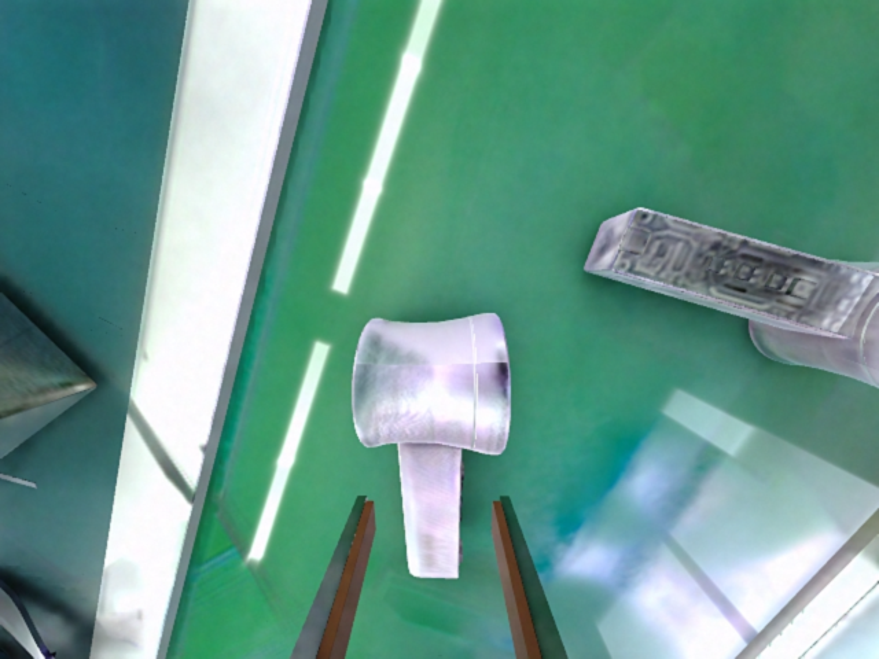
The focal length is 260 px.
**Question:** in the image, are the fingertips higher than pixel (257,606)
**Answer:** Yes

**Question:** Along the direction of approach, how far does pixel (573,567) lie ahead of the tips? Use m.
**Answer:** Around 0.052 metres

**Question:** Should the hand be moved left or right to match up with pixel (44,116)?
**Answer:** Left

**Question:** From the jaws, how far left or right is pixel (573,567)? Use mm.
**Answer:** Right: 95 millimetres

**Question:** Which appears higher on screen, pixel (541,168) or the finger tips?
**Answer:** Pixel (541,168)

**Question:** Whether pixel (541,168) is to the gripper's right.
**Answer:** Yes

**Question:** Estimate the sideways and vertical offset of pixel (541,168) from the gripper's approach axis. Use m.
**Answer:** Right: 0.050 metres and up: 0.141 metres

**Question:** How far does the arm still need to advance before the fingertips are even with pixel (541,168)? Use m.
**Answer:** Around 0.053 metres

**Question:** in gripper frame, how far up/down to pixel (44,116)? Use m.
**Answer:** Up: 0.156 metres

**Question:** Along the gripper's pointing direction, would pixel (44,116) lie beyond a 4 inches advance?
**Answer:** No

